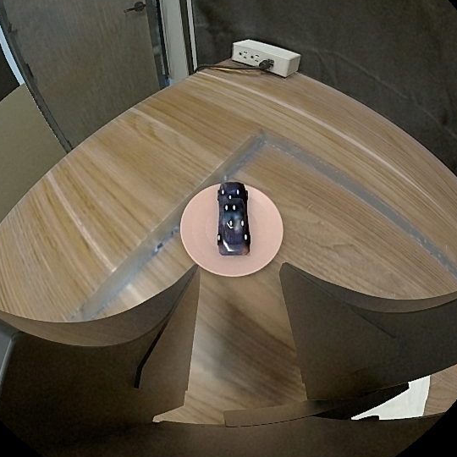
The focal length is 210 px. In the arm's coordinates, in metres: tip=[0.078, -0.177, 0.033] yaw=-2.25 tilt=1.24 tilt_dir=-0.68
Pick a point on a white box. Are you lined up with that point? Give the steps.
White box: pixel (285, 61)
Spot straight below the gripper: (233, 285)
Error right in the image ≈ 0.121 m
Error up in the image ≈ 0.390 m
Image right, in the arm's axes = (cos(yaw), sin(yaw)) = (cos(-2.25), sin(-2.25)) = (-0.628, -0.778)
Image up, in the arm's axes = (-sin(yaw), cos(yaw)) = (0.778, -0.628)
Move = error right × image right + error up × image up = 0.121 × (-0.628, -0.778) + 0.390 × (0.778, -0.628) = (0.227, -0.339) m
Goal = tip + move = (0.078, -0.177) + (0.227, -0.339) = (0.305, -0.516) m
Distance to move = √(0.227² + (-0.339)²) = 0.408 m
Lined up (within 0.02 m)? 0.408 ≥ 0.02, so no
